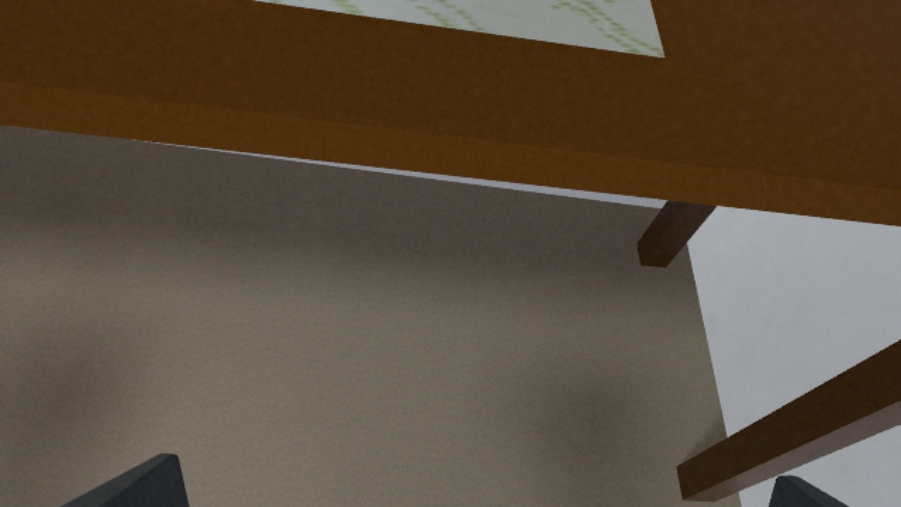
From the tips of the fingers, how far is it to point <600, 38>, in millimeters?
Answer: 243 mm, roughly.
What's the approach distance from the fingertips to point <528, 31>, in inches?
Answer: Roughly 8.8 in.
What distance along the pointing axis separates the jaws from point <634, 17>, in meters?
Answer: Approximately 0.248 m.
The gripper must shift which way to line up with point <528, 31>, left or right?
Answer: The answer is right.
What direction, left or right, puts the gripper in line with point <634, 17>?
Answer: The answer is right.
